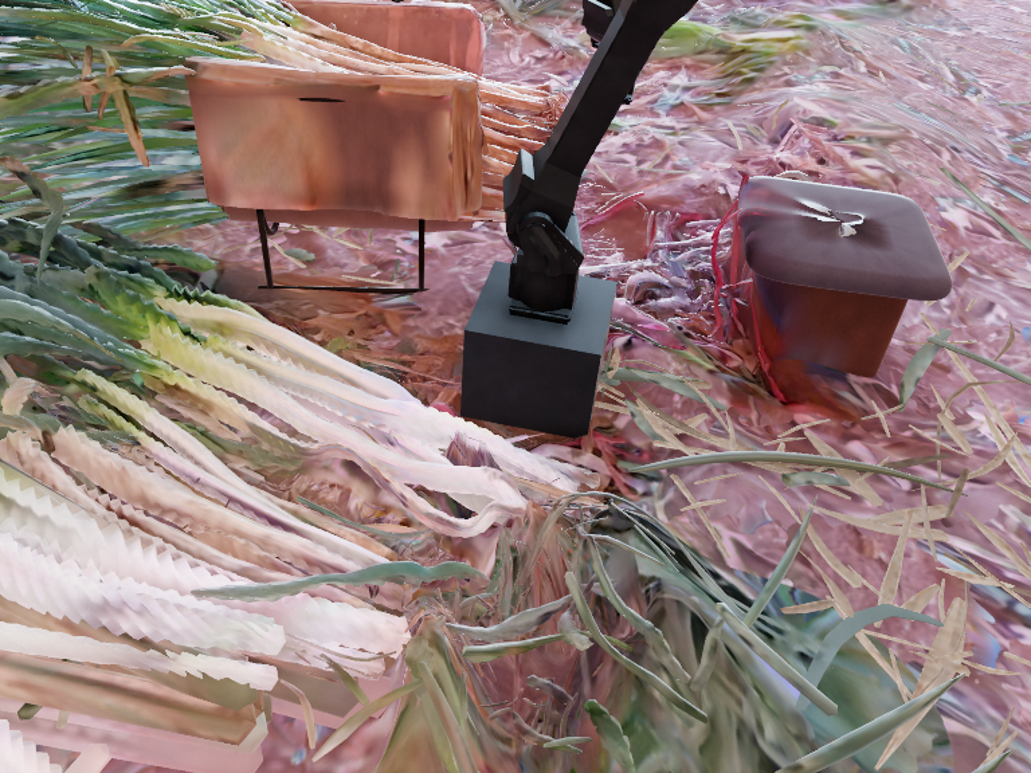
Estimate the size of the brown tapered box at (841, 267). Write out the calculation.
Actual span ≈ 23.3 cm
Opposite edges: (828, 367), (852, 187)
Apparent span = √((852 − 828)² + (367 − 187)²) = 182 px
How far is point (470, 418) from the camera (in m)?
0.964
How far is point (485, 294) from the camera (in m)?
0.945
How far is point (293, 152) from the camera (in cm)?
98.8
